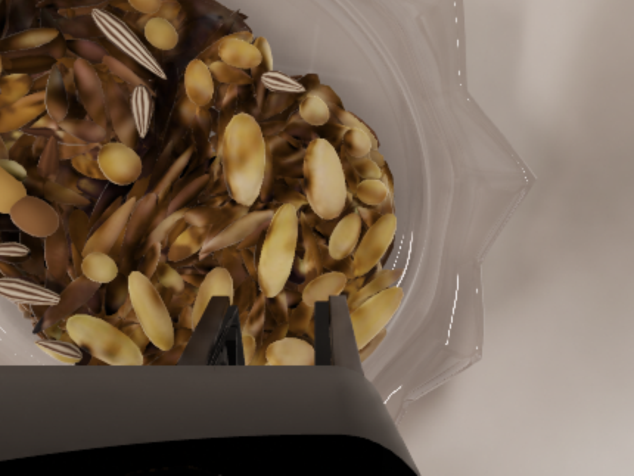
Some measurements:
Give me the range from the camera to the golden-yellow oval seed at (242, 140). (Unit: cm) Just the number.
14.2
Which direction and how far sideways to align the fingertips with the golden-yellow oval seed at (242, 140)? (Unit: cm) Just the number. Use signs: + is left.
+1.2
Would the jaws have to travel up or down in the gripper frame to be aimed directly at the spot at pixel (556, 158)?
up
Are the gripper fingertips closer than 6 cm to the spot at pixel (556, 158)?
no
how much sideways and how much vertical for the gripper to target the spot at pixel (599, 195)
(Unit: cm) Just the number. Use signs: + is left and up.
-10.2, +1.5
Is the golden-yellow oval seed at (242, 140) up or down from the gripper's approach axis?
up
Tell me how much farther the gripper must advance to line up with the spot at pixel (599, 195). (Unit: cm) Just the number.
6.2
